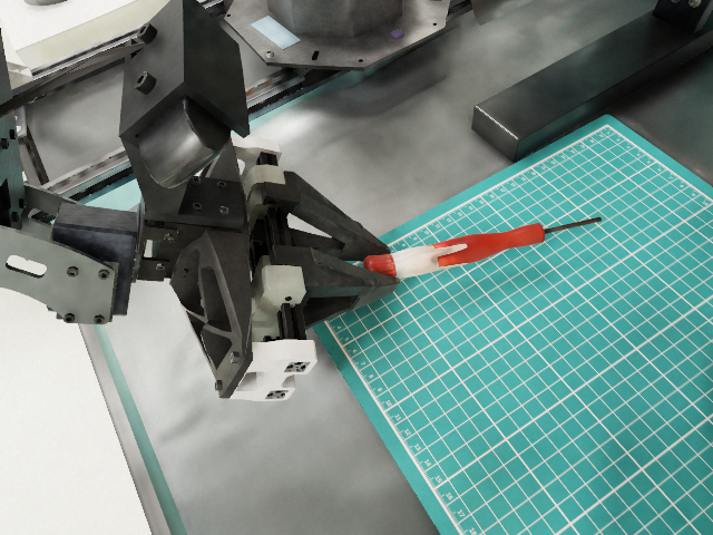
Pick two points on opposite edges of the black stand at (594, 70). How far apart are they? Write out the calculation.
Physical span ≈ 5.6 cm
Edge pixels: (582, 47), (613, 103)
Apparent span = √((613 - 582)² + (103 - 47)²) = 64 px
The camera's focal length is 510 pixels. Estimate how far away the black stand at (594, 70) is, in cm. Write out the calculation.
Distance = focal length × physical span / apparent span = 510 × 5.6 / 64 = 44.6 cm
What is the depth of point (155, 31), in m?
0.184
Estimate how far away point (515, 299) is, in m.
0.332
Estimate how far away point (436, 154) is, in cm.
41.4
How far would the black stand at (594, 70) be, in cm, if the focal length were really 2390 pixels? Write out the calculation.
Distance = focal length × physical span / apparent span = 2390 × 5.6 / 64 = 209.1 cm
